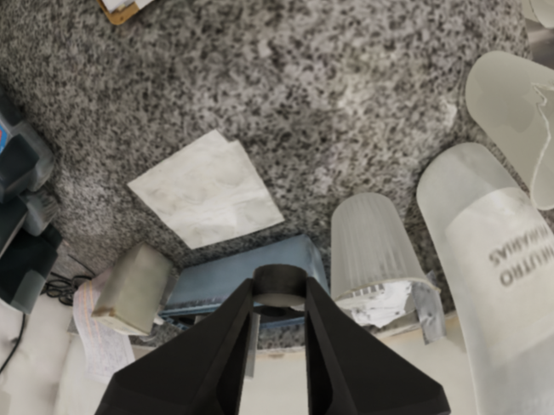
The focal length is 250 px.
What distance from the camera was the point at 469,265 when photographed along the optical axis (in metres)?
0.116

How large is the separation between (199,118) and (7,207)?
254mm

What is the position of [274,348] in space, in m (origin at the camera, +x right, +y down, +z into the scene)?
(-0.003, 0.145, 0.233)

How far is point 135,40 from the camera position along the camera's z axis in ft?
0.415

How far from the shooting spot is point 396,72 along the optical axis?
0.137 meters

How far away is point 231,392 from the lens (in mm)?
76

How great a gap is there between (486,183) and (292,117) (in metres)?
0.142

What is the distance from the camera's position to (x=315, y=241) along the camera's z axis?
259 mm

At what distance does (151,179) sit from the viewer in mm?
208

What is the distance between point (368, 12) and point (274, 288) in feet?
0.521

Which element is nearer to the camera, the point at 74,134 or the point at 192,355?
the point at 192,355

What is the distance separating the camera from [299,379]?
21.8cm

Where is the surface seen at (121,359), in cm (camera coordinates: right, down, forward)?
(-25.5, 25.2, 30.9)

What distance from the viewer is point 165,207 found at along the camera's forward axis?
234mm

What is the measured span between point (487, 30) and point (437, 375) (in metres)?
0.274

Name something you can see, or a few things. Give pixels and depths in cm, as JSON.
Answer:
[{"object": "white detergent bottle", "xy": [504, 244], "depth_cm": 9.9}, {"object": "plastic beaker", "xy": [541, 128], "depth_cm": 6.7}, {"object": "black vial cap", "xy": [277, 285], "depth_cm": 9.8}, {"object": "white cardboard box", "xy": [128, 294], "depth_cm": 23.4}, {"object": "white folded paper towel", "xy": [218, 177], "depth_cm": 20.2}]

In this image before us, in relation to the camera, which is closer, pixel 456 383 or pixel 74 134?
pixel 456 383

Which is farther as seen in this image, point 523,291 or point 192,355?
point 523,291
